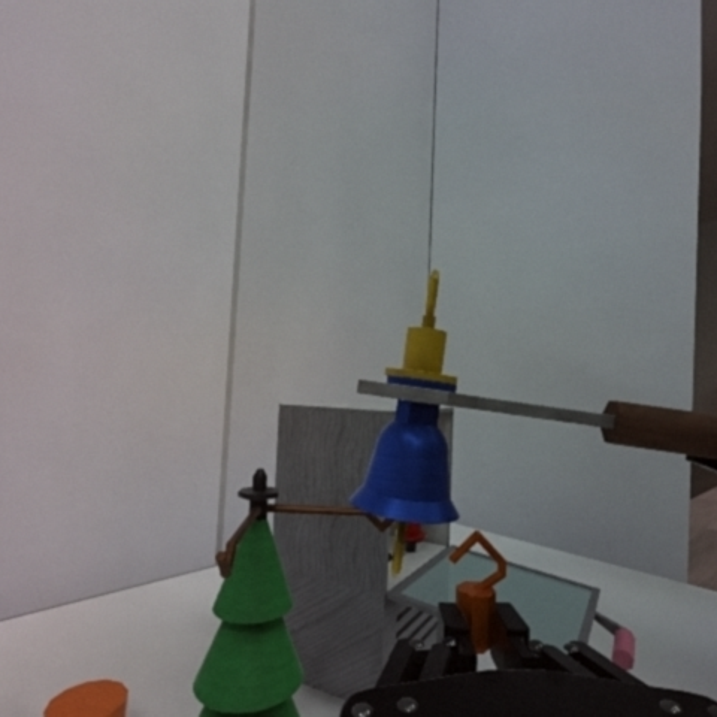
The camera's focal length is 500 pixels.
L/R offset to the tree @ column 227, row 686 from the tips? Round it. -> left by 4 in
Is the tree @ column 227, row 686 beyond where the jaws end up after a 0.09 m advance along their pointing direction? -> no
